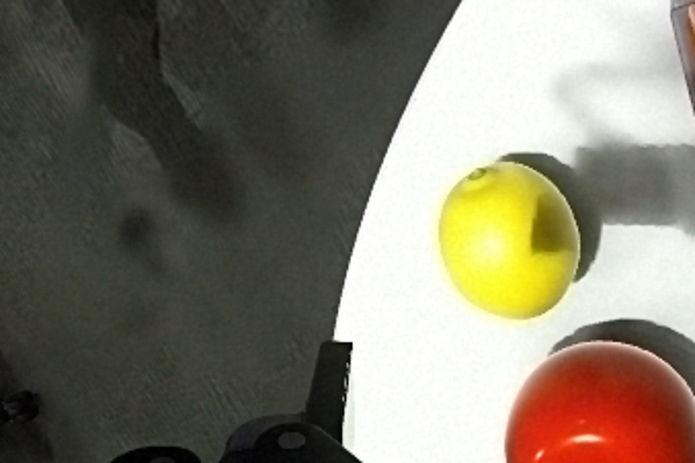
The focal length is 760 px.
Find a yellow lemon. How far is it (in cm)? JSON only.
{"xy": [505, 265], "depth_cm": 27.0}
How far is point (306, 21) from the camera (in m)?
1.11
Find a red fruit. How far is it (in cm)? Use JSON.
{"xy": [593, 421], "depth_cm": 26.6}
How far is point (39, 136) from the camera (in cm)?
135.2
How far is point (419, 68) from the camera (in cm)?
107.8
